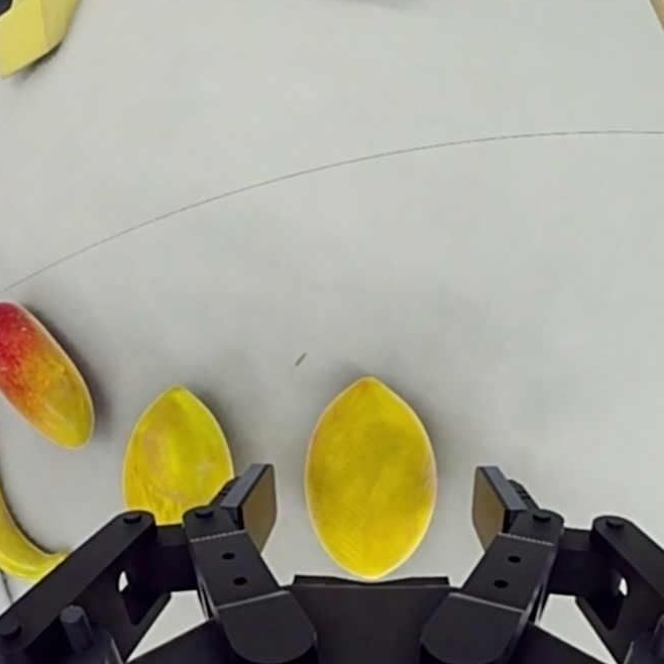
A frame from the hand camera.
quick check: the yellow banana at pixel column 13, row 548 or the yellow lemon at pixel column 346, row 477 closer to cam?
yellow lemon
quick check: the red yellow mango at pixel column 60, row 414 or the yellow block at pixel column 32, row 41 closer to cam?
red yellow mango
quick check: the spot at pixel column 395, row 12 or the spot at pixel column 513, row 494 closer to cam?
spot at pixel column 513, row 494
quick check: the spot at pixel column 556, row 471 or the spot at pixel column 193, row 48 closer to cam?
spot at pixel column 556, row 471
